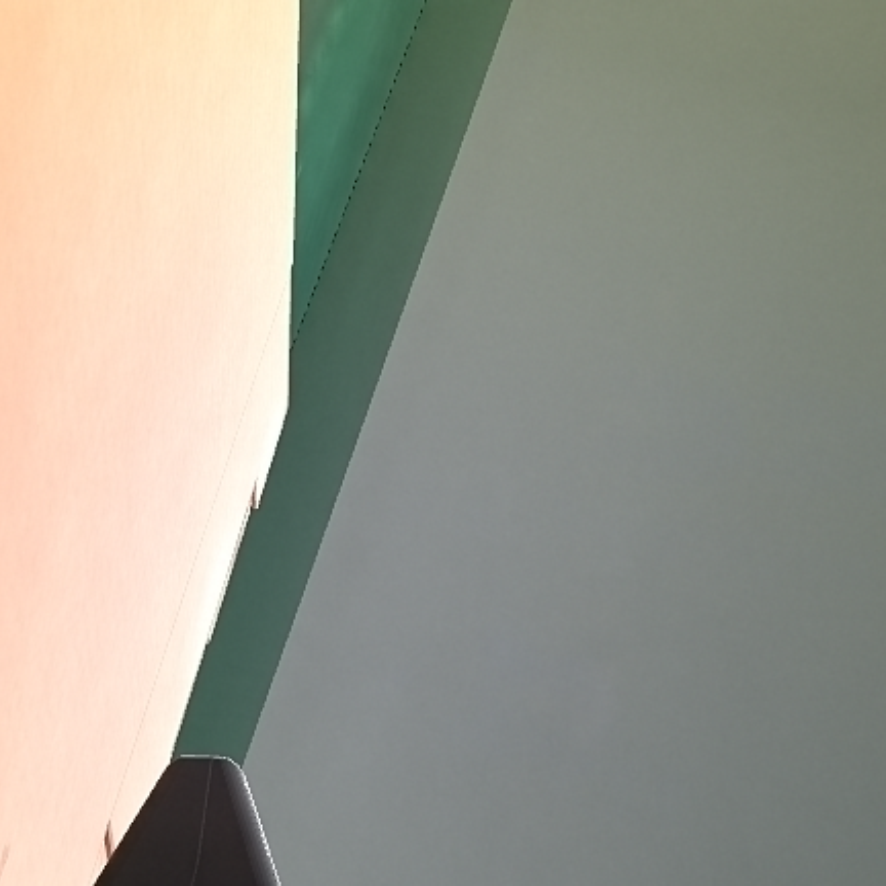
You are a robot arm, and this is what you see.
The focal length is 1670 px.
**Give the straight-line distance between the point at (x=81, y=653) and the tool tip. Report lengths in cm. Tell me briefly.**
Roughly 16.3 centimetres.

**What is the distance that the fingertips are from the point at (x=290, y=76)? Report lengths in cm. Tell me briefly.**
Around 27.5 centimetres, I'd say.

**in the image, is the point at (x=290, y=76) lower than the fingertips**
No.

